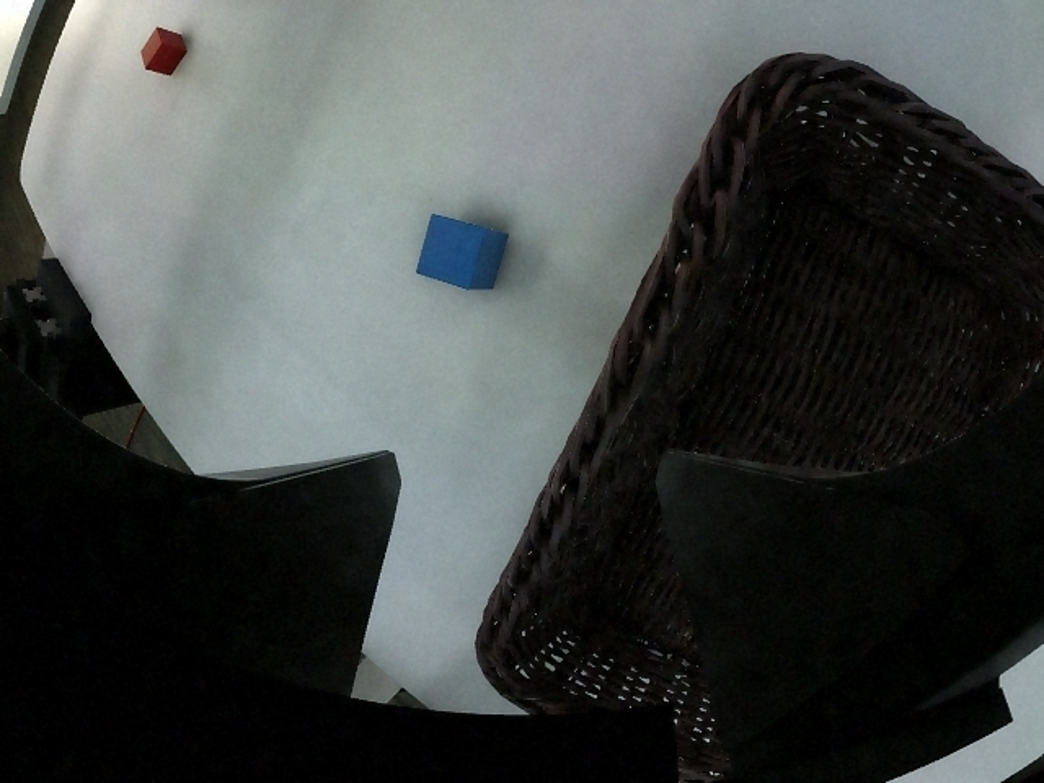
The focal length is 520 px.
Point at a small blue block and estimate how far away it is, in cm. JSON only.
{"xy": [467, 263], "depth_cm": 22.4}
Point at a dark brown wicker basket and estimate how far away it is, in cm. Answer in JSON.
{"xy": [573, 583], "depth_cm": 23.9}
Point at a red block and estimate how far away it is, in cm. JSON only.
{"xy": [162, 54], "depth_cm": 28.9}
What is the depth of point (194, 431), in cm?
36.2
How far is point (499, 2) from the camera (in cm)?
22.1
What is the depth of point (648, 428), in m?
0.20
